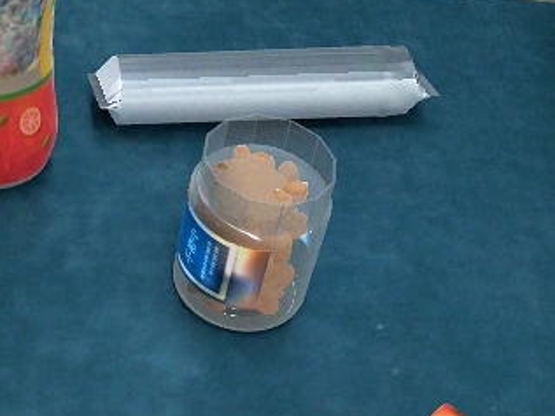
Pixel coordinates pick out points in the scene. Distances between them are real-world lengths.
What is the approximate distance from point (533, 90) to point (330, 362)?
0.914ft

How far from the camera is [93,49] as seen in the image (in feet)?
2.272

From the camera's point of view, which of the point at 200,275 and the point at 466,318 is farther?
the point at 466,318

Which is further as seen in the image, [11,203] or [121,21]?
[121,21]

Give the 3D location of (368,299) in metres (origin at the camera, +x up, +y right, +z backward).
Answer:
(-0.046, 0.045, -0.589)

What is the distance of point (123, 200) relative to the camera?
1.988 feet

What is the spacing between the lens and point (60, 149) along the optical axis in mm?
625

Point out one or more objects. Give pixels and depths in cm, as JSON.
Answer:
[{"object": "clear jar", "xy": [288, 180], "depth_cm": 54.1}, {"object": "wrapped biscuit pack", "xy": [300, 88], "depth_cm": 65.4}]

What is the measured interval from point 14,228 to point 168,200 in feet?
0.271

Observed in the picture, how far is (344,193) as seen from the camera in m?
0.643

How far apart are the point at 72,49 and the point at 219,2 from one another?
11.2 centimetres

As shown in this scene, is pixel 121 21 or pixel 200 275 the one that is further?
pixel 121 21

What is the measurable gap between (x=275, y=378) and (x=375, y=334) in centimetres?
6.0

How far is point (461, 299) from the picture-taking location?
1.975ft

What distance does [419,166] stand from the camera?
67.2 cm

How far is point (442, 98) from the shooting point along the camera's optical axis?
2.374 feet

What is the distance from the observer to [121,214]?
0.599 m

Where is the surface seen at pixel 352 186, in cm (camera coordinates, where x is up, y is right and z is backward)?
(1.2, 4.1, -64.9)
